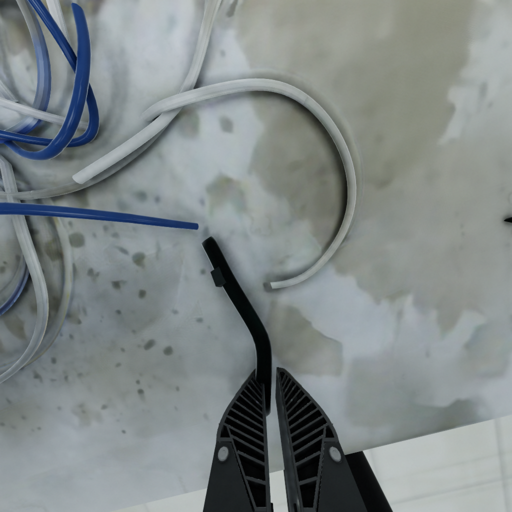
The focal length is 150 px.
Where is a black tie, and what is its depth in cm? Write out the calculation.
Location: (222, 272)
Opposite edges: (213, 236), (271, 386)
Apparent size = √((271 − 213)² + (386 − 236)²) = 161 px
True size ≈ 10.8 cm
Distance = focal length × true size ÷ apparent size = 150 × 10.8 ÷ 161 = 10.1 cm
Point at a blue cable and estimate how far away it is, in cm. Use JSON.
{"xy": [41, 91], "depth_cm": 9.3}
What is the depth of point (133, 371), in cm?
13.0
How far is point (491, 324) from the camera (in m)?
0.124
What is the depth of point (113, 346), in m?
0.127
